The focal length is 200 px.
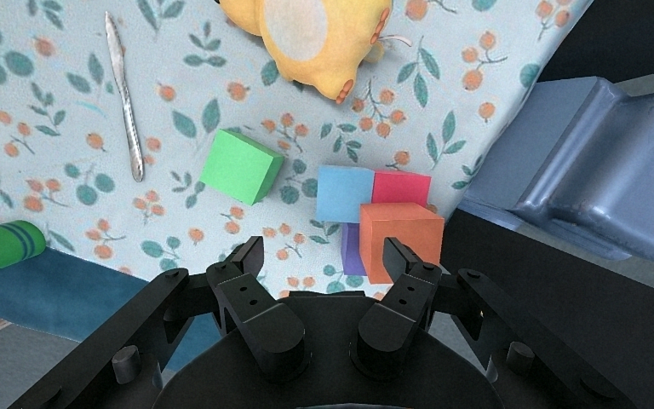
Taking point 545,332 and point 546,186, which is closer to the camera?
point 545,332

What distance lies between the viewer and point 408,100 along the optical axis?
29.6 cm

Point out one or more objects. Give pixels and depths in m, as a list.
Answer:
- pinkish-red cube (411,190): 0.257 m
- green cube (240,156): 0.245 m
- silver table knife (115,54): 0.279 m
- light blue cube (352,182): 0.255 m

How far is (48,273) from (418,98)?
69.7 cm

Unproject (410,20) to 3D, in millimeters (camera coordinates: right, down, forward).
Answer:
(113, -249, 273)

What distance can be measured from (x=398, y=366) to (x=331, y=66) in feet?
0.816

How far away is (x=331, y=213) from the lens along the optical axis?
264 millimetres

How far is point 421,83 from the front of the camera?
29.1 centimetres

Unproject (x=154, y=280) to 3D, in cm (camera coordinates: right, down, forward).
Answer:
(-7.2, 3.2, 8.5)

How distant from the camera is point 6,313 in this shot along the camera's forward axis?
1.257ft

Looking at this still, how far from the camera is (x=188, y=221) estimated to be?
339 mm

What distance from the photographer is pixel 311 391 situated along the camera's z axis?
47 millimetres

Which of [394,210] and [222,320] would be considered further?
[394,210]

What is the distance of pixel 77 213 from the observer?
33.5 cm

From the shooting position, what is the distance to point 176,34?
27.5cm

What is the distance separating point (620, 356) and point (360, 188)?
12.60 inches

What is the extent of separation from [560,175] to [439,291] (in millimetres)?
466

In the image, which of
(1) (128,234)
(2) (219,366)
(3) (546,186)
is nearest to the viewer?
(2) (219,366)
